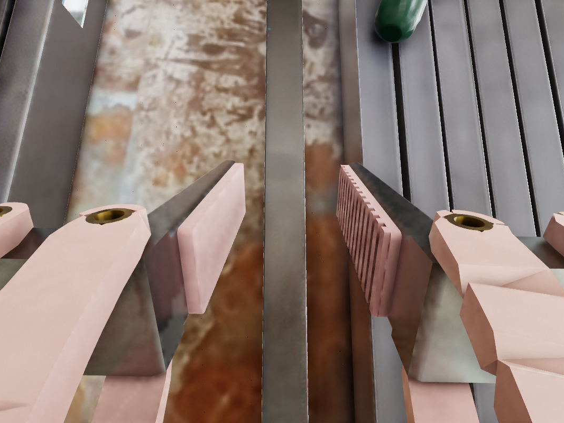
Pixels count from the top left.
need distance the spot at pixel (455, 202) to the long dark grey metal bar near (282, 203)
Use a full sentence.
The segment joining the spot at pixel (455, 202) and the long dark grey metal bar near (282, 203) has a length of 8.1 centimetres.
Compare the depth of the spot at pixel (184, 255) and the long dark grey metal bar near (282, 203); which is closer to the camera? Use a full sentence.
Out of the spot at pixel (184, 255) and the long dark grey metal bar near (282, 203), closest to the camera is the spot at pixel (184, 255).
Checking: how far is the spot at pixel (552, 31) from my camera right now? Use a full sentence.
The estimated depth of the spot at pixel (552, 31) from the camera is 15.2 centimetres.
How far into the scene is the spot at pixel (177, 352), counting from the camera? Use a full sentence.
By my estimate, the spot at pixel (177, 352) is 15.7 centimetres from the camera.
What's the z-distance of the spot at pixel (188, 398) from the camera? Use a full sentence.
Along the camera's viewing axis, the spot at pixel (188, 398) is 15.3 centimetres out.
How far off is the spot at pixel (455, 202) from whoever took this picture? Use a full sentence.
By my estimate, the spot at pixel (455, 202) is 13.5 centimetres from the camera.
